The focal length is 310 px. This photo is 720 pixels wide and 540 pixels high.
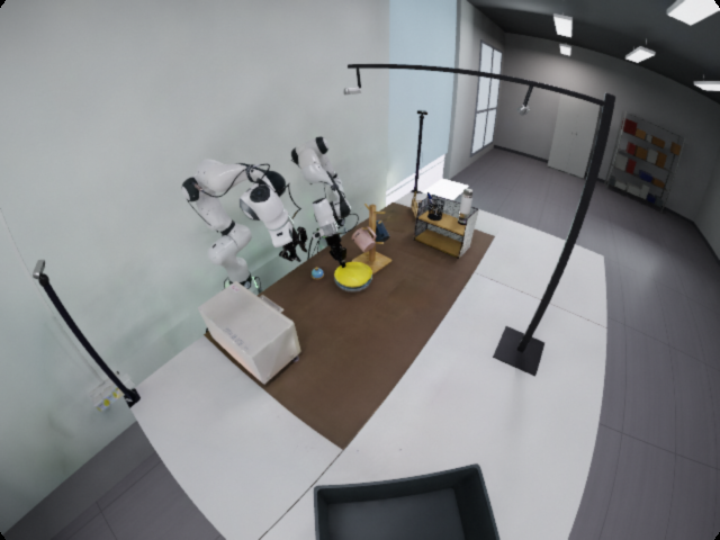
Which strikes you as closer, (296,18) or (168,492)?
(168,492)

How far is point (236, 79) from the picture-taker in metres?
1.379

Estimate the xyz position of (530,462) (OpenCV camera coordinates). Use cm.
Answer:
(55.9, 63.2, 75.8)

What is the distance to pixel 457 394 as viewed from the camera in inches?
39.50

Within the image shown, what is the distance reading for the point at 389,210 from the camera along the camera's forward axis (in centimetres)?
212.6

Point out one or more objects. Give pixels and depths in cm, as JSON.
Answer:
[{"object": "toaster oven", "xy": [225, 315], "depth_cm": 104.4}, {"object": "yellow plate", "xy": [353, 269], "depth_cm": 153.0}]

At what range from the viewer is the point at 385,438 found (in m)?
0.884

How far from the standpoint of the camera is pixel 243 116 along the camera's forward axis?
5.017ft

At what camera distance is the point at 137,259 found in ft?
4.305

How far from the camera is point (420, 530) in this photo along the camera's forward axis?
2.067 feet

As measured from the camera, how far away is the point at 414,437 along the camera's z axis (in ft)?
2.897

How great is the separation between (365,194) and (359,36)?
1460mm

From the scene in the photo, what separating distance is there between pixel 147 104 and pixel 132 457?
2.027m

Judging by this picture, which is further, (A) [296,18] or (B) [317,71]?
(B) [317,71]

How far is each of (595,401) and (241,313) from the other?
1.431 metres

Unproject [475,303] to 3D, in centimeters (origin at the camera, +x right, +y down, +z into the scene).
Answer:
(54.6, 15.7, 137.7)

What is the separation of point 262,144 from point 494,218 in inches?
65.38

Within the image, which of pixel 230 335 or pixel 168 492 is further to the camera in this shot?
pixel 168 492
